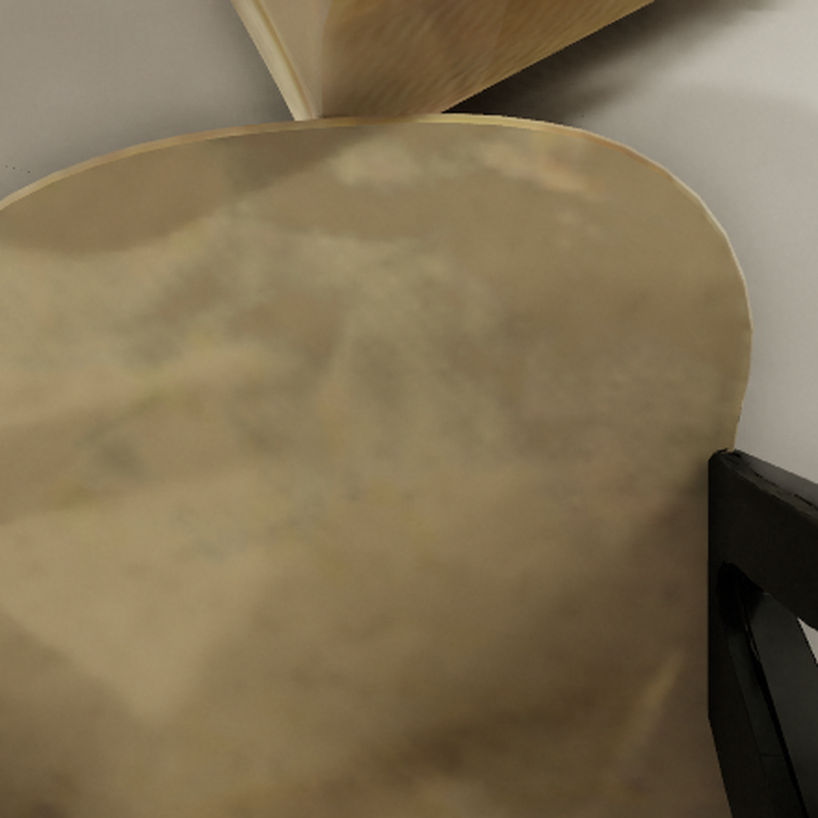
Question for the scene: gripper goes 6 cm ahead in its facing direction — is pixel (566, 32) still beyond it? No
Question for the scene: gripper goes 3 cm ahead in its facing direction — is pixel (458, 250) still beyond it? No
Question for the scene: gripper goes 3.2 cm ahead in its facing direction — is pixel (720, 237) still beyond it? No
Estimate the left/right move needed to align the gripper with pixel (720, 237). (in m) 0.046 m right
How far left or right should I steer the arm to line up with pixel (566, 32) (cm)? 3.3 cm right
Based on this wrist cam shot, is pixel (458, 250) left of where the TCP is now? No
